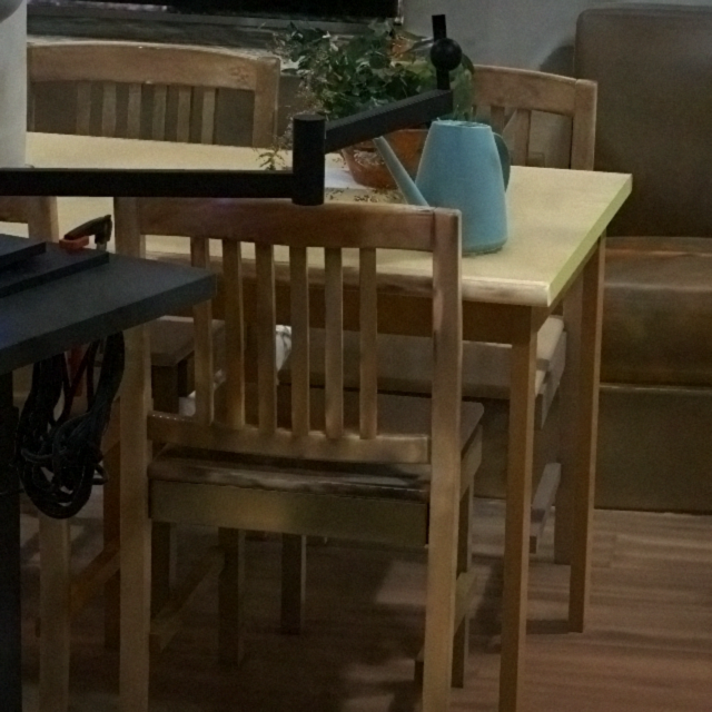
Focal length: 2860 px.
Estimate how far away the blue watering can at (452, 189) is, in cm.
392.5
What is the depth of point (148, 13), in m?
5.95
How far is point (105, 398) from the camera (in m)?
3.58
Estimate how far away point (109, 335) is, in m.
3.42
